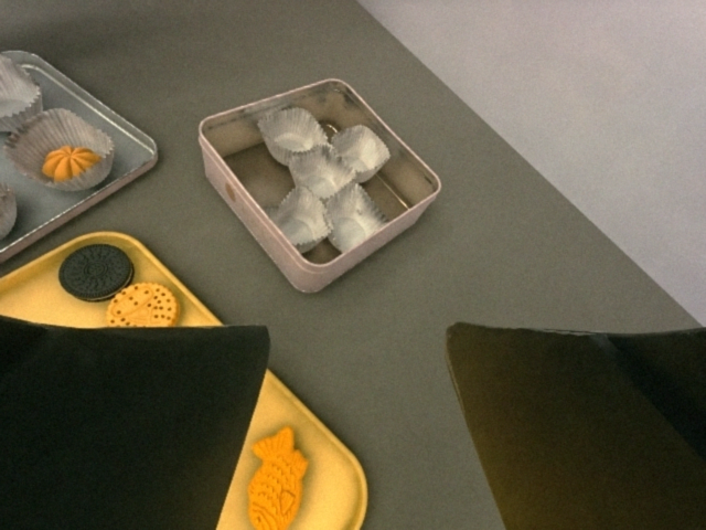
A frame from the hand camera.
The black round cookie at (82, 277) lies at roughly 24cm from the camera.
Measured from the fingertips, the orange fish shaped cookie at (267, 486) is 18cm away.
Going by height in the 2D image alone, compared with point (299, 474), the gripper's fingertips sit higher.
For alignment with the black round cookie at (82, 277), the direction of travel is left.
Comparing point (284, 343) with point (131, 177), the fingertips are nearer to point (284, 343).
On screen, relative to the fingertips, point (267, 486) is lower.
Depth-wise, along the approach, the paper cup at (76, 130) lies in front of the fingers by 23cm.
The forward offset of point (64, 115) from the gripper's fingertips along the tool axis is 23cm.
